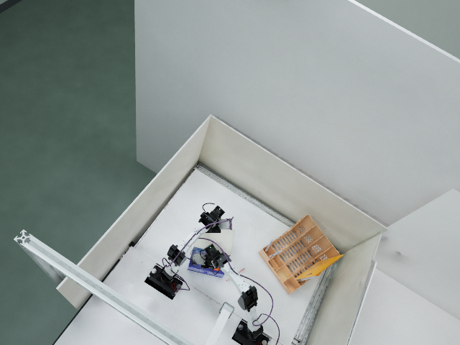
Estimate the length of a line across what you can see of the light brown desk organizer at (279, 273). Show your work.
Physical size ≈ 40.9 cm
Opposite edges: (273, 273), (324, 234)
Size in the image = sqrt((324 - 273)^2 + (273 - 234)^2) = 64 px
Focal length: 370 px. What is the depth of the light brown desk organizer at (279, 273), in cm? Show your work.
Depth = focal length * physical size / size in the image = 370 * 40.9 / 64 = 236.5 cm
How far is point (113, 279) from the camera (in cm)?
214.5
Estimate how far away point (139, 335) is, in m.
2.036
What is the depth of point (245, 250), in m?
2.407
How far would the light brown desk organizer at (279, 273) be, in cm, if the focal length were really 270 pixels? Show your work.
Depth = focal length * physical size / size in the image = 270 * 40.9 / 64 = 172.5 cm
